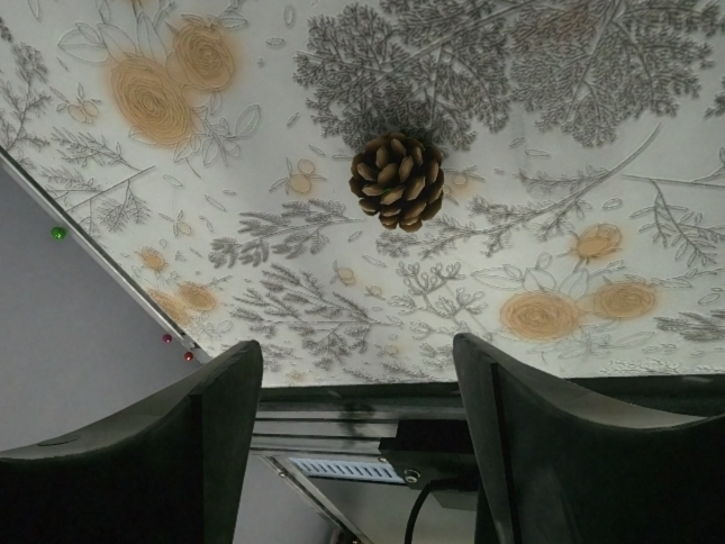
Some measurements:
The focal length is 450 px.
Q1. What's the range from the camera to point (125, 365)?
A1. Measured from the camera, point (125, 365) is 0.403 metres away.

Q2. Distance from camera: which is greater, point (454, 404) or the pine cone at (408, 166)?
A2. Comparing the pine cone at (408, 166) and point (454, 404), the more distant object is point (454, 404).

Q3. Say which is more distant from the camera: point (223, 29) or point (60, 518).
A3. Seen from the camera, of point (223, 29) and point (60, 518) the further one is point (223, 29).

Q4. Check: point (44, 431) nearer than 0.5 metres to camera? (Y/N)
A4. Y

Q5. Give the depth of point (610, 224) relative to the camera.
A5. The depth at point (610, 224) is 0.191 metres.

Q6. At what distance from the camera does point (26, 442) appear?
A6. Along the camera's viewing axis, point (26, 442) is 0.330 metres out.

